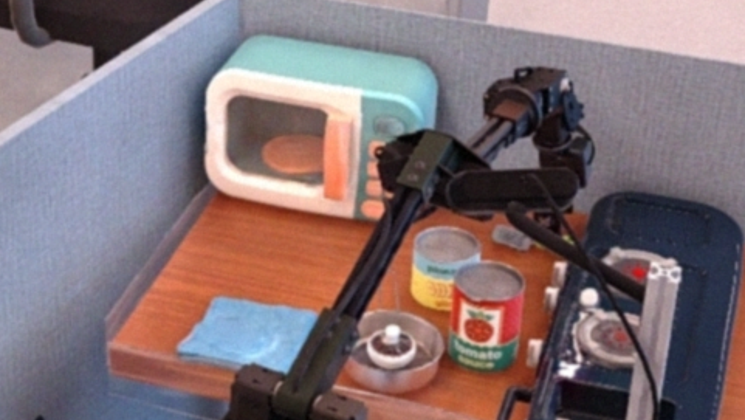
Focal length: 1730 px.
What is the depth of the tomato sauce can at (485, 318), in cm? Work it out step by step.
Physical size ≈ 10.3 cm
Edges: (481, 371), (491, 262)
Size in pixels = √((491 - 481)² + (371 - 262)²) = 109 px
Depth = focal length × physical size / size in pixels = 1730 × 10.3 / 109 = 163.5 cm
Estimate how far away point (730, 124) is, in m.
1.777
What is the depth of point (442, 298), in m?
1.683
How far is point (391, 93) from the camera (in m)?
1.763
